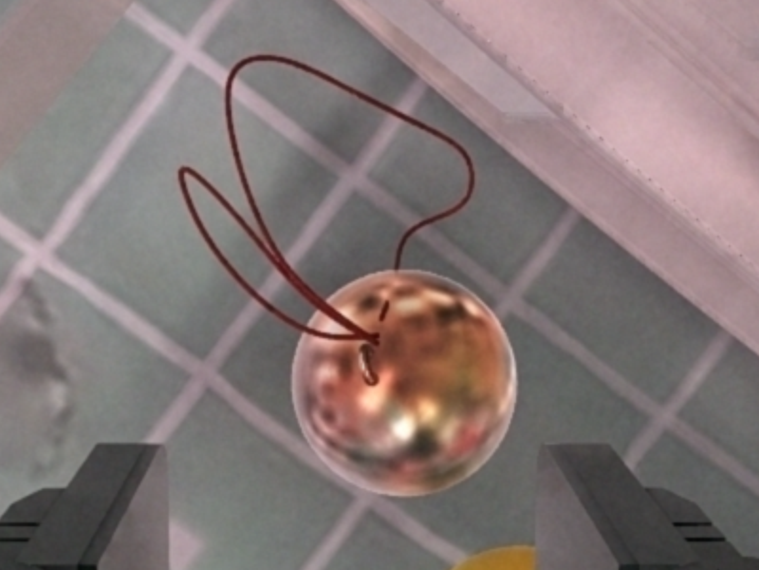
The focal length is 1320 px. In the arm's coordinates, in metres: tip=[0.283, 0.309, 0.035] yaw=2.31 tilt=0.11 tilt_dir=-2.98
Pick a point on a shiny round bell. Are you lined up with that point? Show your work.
Shiny round bell: at (414, 399)
Spot straight below the gripper: (325, 448)
Gap right in the image: about 0.009 m
Gap up in the image: about 0.012 m
Image right, in the arm's axes = (cos(yaw), sin(yaw)) = (cos(2.31), sin(2.31)) = (-0.674, 0.739)
Image up, in the arm's axes = (-sin(yaw), cos(yaw)) = (-0.739, -0.674)
Move = gap right * image right + gap up * image up = 0.009 * (-0.674, 0.739) + 0.012 * (-0.739, -0.674) = (-0.015, -0.001) m
Target = tip + move = (0.283, 0.309) + (-0.015, -0.001) = (0.268, 0.308) m
Distance to move = sqrt((-0.015)^2 + (-0.001)^2) = 0.015 m
Lined up (within 0.02 m)? 0.015 < 0.02, so yes
